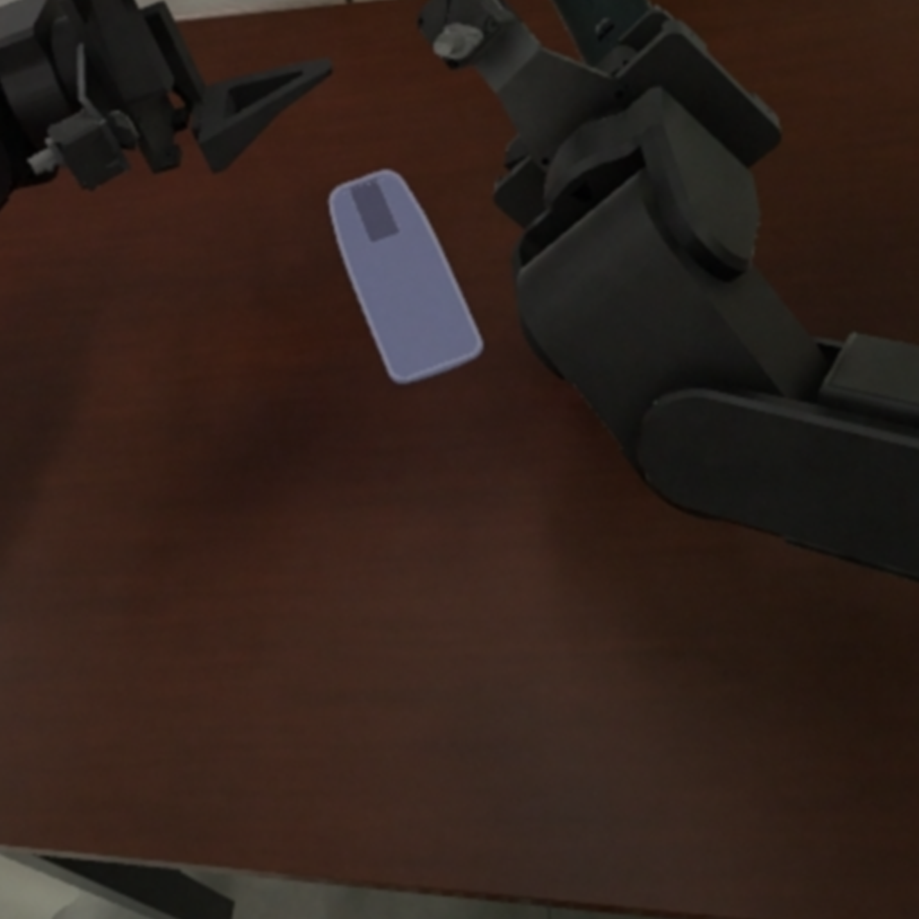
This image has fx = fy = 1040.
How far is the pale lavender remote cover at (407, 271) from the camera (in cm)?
60.2
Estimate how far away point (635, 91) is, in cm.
40.3
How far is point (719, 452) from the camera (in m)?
0.327
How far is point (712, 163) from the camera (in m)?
0.370
